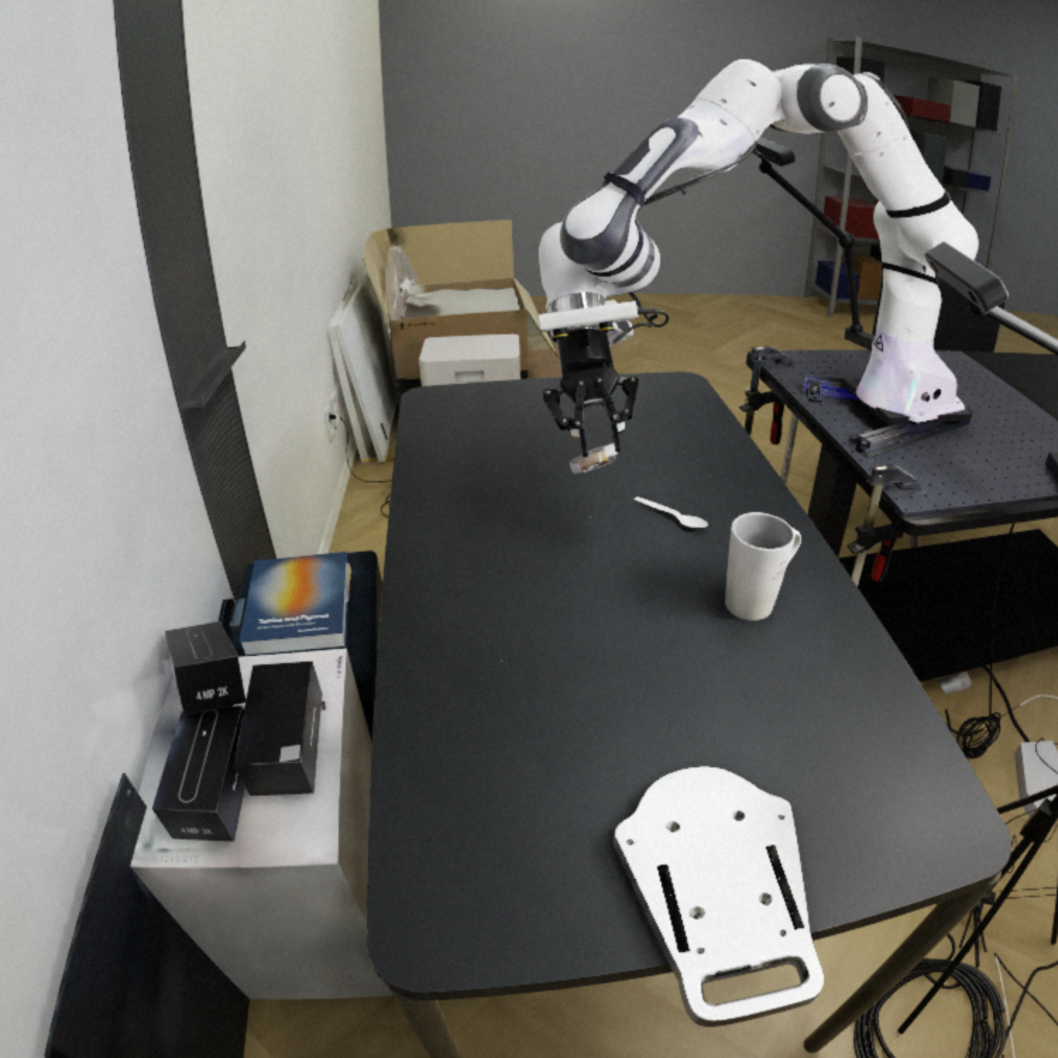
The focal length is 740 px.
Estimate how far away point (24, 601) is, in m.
0.739
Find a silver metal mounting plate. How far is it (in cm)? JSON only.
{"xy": [710, 825], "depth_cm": 69.8}
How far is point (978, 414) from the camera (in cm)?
135.9
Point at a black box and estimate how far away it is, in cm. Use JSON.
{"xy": [274, 761], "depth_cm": 93.4}
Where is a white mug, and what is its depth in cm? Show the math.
Pixel: (758, 573)
Endpoints: (731, 613), (773, 516)
Apparent span = √((773 − 731)² + (613 − 516)²) = 106 px
Physical span ≈ 14.4 cm
Distance = focal length × physical span ÷ apparent span = 740 × 14.4 ÷ 106 = 100.5 cm
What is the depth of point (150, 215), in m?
1.085
